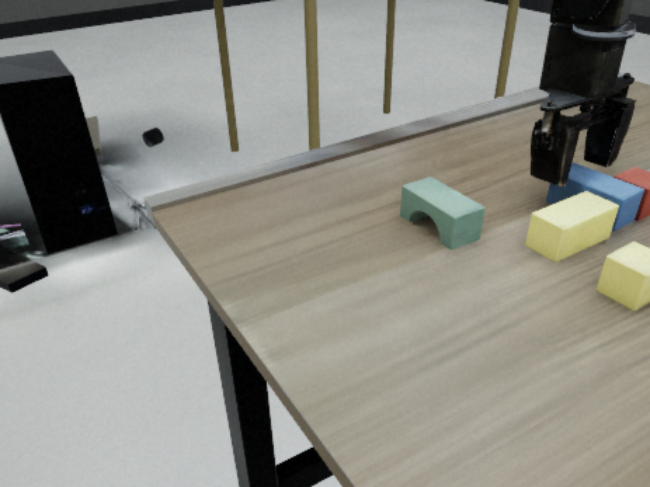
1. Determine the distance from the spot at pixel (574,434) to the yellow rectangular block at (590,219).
178 mm
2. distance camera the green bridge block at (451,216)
418 mm
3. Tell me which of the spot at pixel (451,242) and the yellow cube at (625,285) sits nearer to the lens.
The yellow cube at (625,285)
